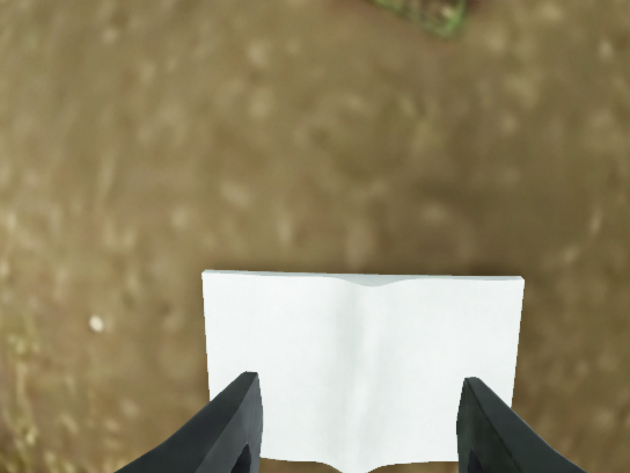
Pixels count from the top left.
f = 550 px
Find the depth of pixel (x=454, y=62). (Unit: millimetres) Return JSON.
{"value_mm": 117}
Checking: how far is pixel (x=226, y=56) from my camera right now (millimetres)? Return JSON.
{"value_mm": 121}
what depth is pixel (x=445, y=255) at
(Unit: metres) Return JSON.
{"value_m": 0.125}
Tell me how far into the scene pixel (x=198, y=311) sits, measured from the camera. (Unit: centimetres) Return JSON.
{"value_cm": 13.3}
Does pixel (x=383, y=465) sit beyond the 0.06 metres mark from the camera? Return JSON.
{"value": true}
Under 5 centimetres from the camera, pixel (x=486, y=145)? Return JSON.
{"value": false}
